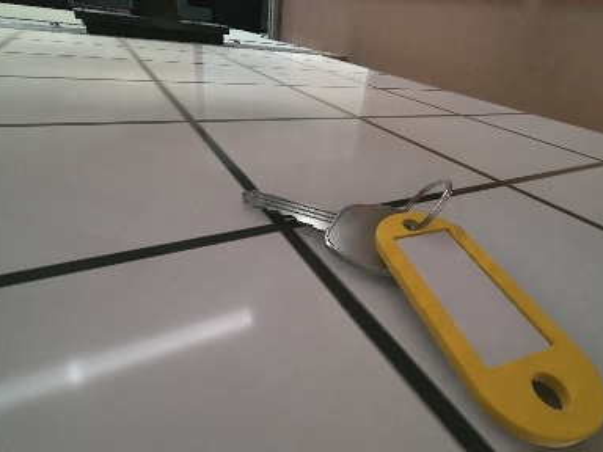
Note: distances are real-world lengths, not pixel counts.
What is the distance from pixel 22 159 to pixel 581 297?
0.159 meters

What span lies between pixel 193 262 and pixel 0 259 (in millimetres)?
36

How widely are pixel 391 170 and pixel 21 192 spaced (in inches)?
4.65

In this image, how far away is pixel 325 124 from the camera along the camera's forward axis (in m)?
0.182

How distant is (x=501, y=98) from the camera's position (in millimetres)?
384

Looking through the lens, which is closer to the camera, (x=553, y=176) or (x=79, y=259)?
(x=79, y=259)

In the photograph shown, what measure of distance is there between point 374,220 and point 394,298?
0.92 inches

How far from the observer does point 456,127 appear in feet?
0.692

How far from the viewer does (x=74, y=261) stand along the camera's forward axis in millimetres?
69

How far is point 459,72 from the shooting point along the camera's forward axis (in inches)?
16.78

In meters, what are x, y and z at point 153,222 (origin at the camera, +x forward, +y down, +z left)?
(0.084, -0.001, 0.036)

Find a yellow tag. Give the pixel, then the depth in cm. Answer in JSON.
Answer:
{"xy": [471, 311], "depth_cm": 5.9}

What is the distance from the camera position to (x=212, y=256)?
7.5 cm

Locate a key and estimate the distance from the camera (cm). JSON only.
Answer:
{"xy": [355, 228], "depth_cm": 8.2}

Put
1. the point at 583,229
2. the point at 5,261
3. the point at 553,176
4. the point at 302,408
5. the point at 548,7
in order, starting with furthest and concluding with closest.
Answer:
the point at 548,7 > the point at 553,176 > the point at 583,229 > the point at 5,261 > the point at 302,408

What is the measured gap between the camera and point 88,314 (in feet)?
0.191

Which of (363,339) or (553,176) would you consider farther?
(553,176)

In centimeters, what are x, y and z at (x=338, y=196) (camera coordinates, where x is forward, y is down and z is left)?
(10.7, -0.9, -1.2)

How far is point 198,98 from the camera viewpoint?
204 mm
